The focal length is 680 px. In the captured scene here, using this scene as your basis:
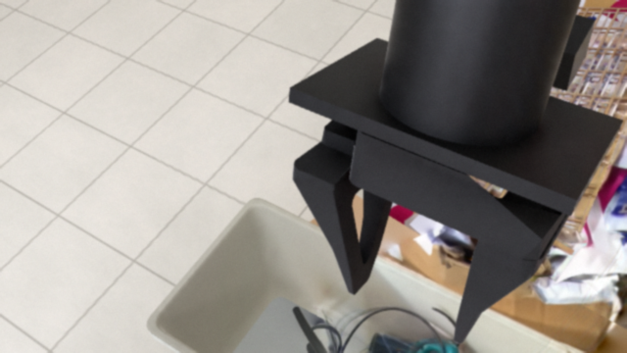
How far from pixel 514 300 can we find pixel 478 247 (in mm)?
1111

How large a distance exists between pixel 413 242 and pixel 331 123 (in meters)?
1.089

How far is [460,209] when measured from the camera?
22.3 cm

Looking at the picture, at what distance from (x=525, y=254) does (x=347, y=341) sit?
4.223ft

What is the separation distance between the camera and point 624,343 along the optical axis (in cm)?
117.4

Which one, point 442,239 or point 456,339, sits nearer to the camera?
point 456,339

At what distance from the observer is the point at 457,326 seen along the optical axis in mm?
271

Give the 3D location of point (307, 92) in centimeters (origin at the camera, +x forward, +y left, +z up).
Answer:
(23.6, 0.2, 2.9)

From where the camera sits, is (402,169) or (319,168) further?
(319,168)

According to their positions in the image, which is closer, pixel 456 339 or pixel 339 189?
pixel 339 189

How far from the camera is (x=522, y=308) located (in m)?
1.264

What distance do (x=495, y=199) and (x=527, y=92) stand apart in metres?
0.035

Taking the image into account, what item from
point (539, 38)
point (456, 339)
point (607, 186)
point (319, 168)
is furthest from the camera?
point (607, 186)

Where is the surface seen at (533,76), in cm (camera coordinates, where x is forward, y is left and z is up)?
(20.8, -6.8, 3.1)

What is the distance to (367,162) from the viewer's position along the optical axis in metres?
0.234

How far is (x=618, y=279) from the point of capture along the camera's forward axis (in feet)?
3.990

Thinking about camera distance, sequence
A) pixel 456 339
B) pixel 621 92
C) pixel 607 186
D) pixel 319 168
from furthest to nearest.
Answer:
1. pixel 621 92
2. pixel 607 186
3. pixel 456 339
4. pixel 319 168

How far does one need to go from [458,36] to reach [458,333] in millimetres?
130

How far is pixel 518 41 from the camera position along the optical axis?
198mm

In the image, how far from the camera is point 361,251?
0.986 feet

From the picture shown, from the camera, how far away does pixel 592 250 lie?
120.4 centimetres

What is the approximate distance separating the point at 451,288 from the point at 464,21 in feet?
3.917

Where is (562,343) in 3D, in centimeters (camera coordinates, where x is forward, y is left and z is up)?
(125.0, -46.0, -30.8)
